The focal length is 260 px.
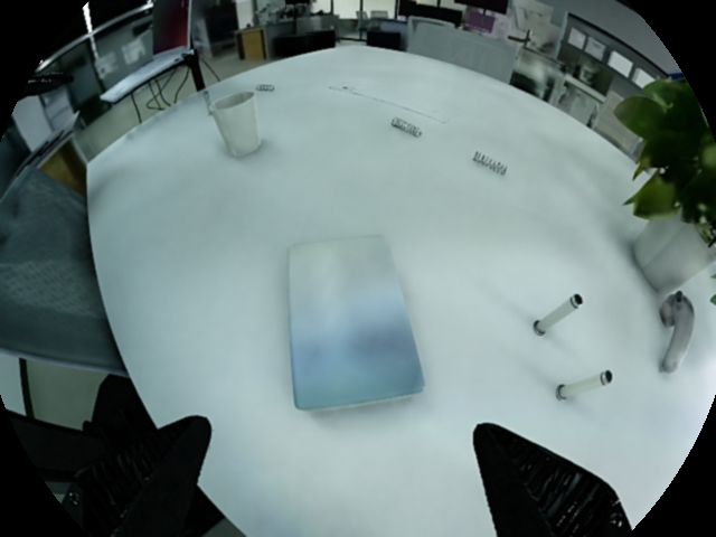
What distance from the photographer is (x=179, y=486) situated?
0.152ft

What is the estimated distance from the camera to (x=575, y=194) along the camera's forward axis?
1.028ft

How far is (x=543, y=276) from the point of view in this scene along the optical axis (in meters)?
0.226

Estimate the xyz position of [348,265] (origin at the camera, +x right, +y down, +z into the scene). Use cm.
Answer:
(-0.7, -0.2, 18.9)

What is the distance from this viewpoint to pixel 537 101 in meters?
0.601

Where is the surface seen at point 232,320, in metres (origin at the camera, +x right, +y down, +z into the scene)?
(-0.105, 0.044, 0.199)

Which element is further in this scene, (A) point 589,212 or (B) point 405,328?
(A) point 589,212

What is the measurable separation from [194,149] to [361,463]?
49.5 cm

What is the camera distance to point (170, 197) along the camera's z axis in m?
0.290

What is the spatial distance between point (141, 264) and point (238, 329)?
6.46 inches

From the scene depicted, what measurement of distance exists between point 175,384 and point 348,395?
0.490 ft

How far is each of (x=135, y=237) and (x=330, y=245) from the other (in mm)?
272

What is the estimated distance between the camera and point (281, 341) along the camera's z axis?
0.627 feet

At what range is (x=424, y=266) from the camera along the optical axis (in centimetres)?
23.1

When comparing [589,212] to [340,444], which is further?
[589,212]

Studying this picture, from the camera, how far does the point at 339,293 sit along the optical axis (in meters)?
0.177

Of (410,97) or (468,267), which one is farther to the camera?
(410,97)
